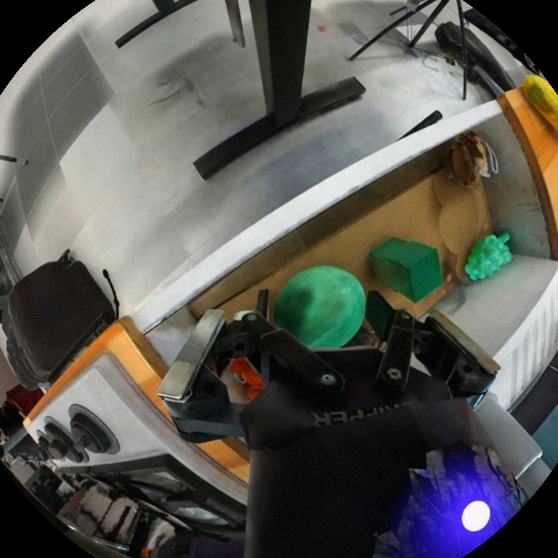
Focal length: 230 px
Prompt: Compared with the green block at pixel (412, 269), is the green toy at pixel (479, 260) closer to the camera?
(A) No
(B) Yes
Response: (A) No

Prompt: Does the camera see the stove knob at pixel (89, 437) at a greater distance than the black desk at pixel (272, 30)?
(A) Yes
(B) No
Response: (B) No

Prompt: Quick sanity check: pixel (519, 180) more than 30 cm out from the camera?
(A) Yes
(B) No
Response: (B) No

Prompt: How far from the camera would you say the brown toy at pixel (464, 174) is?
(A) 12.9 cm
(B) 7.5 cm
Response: (A) 12.9 cm

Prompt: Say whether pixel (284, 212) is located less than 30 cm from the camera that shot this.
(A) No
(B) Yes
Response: (B) Yes

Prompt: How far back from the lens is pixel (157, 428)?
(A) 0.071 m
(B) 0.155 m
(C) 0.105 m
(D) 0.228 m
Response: (C) 0.105 m

